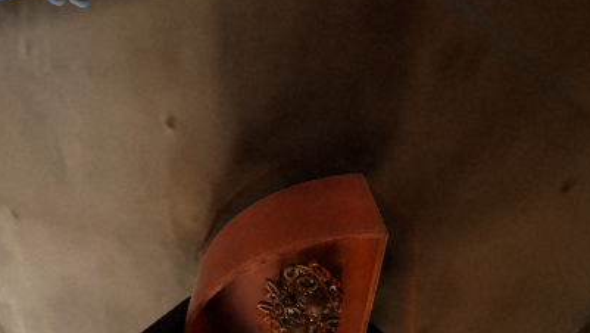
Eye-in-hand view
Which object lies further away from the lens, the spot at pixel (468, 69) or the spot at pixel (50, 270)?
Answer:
The spot at pixel (50, 270).
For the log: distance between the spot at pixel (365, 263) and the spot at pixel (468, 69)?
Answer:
4.9 centimeters.
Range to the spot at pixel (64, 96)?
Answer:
8.4 centimeters.
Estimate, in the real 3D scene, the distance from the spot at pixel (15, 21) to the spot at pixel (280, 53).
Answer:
6.3 centimeters.
